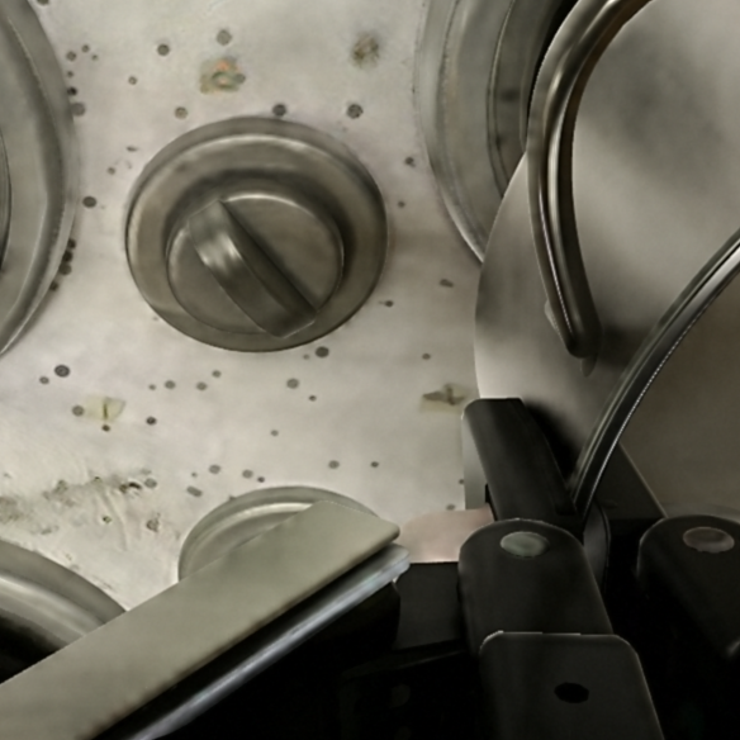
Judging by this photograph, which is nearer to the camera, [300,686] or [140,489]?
[300,686]

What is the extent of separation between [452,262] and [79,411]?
8.9 cm

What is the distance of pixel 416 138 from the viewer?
26.1 cm

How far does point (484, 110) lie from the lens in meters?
0.246

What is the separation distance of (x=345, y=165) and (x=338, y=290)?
0.094 ft

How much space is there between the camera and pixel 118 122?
255mm

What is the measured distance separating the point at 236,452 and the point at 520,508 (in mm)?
174

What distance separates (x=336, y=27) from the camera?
0.247 metres

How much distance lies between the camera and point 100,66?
0.814 feet

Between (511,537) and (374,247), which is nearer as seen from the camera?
(511,537)

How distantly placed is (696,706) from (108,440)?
197 millimetres

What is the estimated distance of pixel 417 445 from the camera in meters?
0.308

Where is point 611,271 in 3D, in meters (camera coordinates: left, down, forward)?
(-0.026, -0.011, 0.146)

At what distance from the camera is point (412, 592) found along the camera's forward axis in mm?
128

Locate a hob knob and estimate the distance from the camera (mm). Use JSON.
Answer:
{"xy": [252, 250], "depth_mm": 256}

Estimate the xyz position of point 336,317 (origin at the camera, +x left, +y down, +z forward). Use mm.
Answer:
(7, -11, 279)

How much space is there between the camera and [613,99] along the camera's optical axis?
0.162 m

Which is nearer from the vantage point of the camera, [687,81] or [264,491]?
[687,81]
